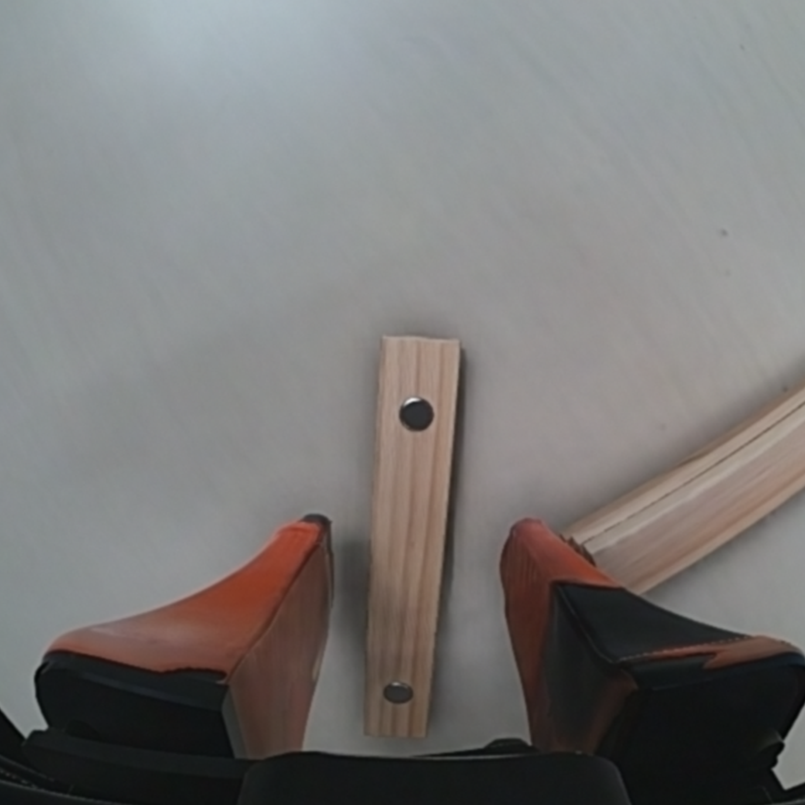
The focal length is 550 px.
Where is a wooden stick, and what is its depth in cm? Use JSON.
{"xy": [406, 658], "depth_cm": 11.9}
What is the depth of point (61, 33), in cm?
11.6
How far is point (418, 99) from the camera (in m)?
0.12
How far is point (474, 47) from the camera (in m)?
0.12
